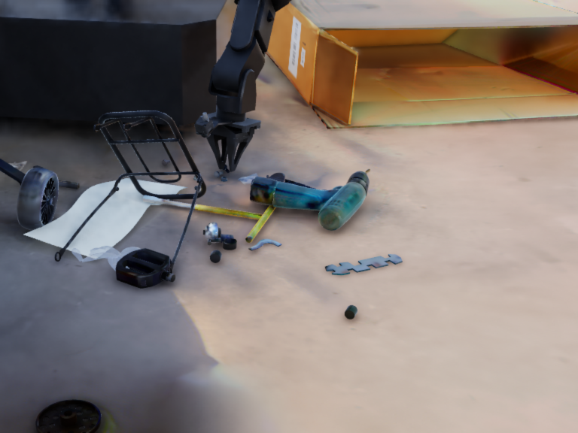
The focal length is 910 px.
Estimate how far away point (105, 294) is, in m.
1.35
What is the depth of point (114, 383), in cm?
115.0
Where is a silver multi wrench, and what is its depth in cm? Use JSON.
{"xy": [349, 267], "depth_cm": 144.0}
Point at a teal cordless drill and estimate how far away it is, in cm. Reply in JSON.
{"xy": [269, 192], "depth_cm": 160.5}
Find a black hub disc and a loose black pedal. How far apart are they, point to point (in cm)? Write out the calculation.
Black hub disc: at (69, 417), depth ≈ 106.1 cm
Loose black pedal: at (146, 261), depth ≈ 139.4 cm
Offset in the image plane ≈ 16.9 cm
Depth offset = 139.4 - 106.1 = 33.3 cm
Total distance = √(offset in the image plane² + depth offset²) = √(16.9² + 33.3²) = 37.3 cm
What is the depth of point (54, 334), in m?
1.25
